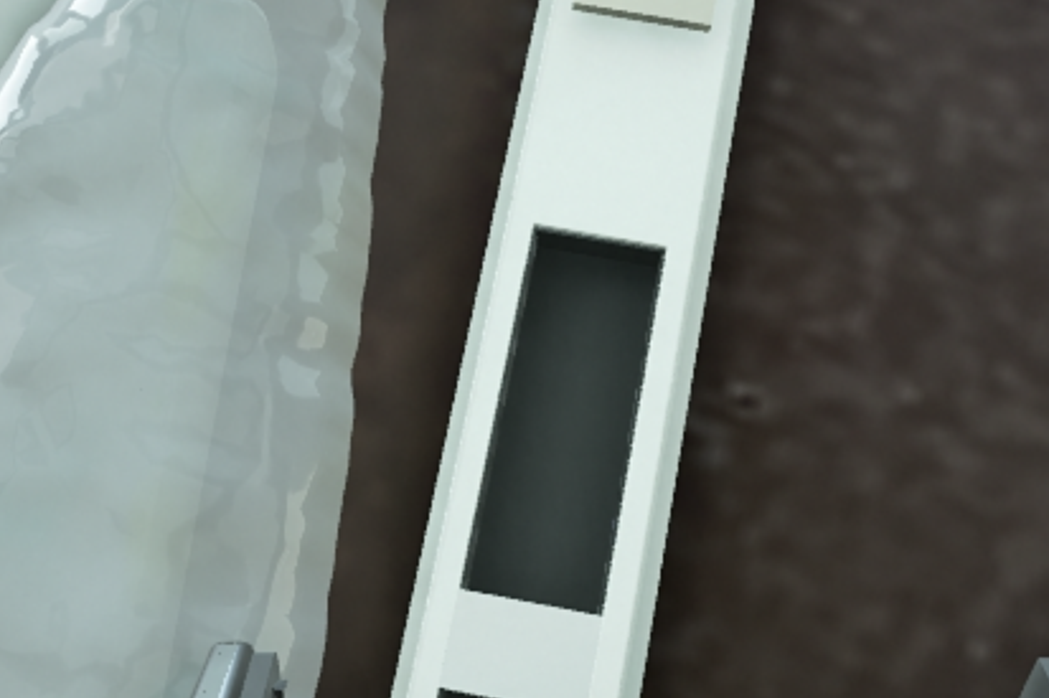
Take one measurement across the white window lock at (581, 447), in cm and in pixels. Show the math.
Actual size ≈ 2.7 cm
Edges: (449, 420), (677, 468)
Apparent size = √((677 − 449)² + (468 − 420)²) = 233 px
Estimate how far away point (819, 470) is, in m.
0.14
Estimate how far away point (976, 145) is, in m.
0.16
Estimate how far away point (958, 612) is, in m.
0.14
